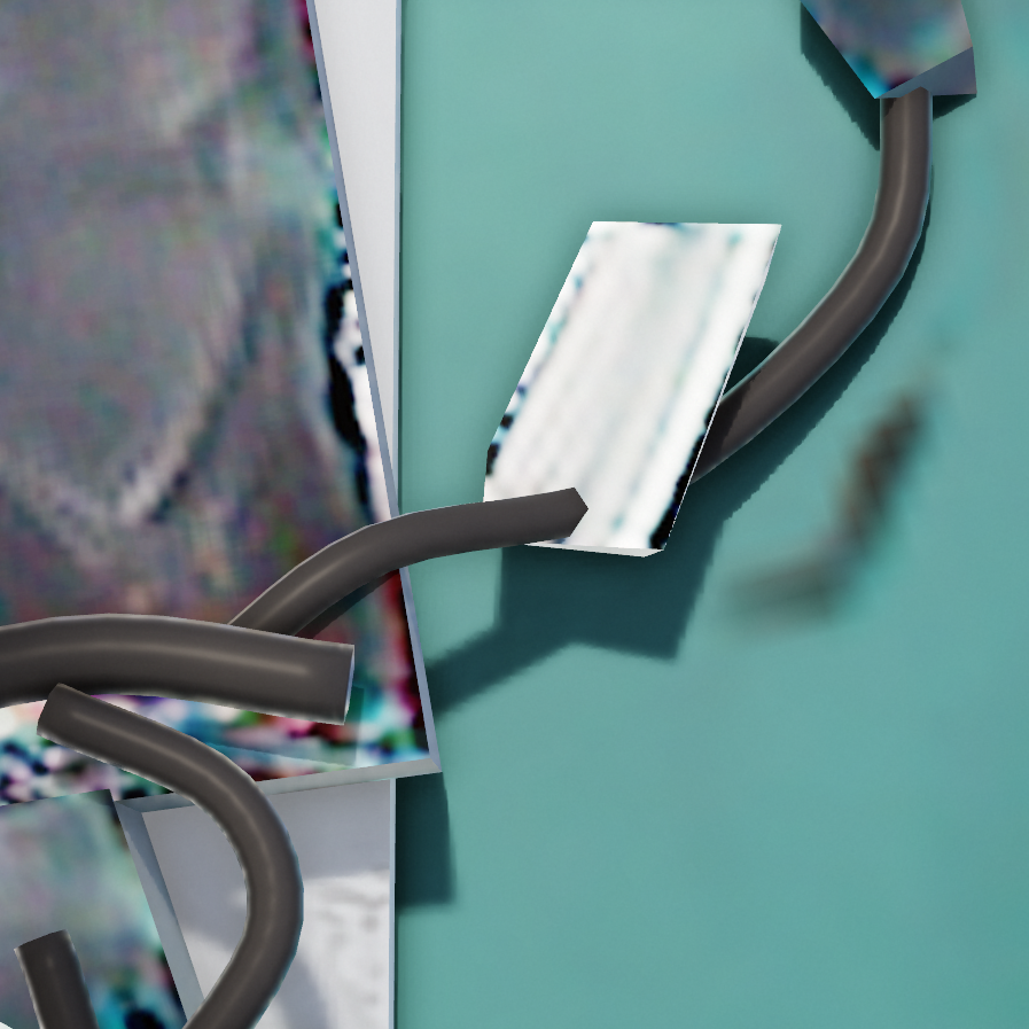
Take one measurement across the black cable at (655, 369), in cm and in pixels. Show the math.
Real span ≈ 2.5 cm
Endpoints: (564, 285), (740, 448)
Span in pixels = √((740 − 564)² + (448 − 285)²) = 240 px
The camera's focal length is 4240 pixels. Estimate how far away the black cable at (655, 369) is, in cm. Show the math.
Distance = focal length × real span ÷ span in pixels = 4240 × 2.5 ÷ 240 = 44.2 cm
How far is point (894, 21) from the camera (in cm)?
45.0
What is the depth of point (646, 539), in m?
0.43
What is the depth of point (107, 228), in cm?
43.3
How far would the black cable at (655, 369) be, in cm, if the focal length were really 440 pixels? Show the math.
Distance = focal length × real span ÷ span in pixels = 440 × 2.5 ÷ 240 = 4.6 cm
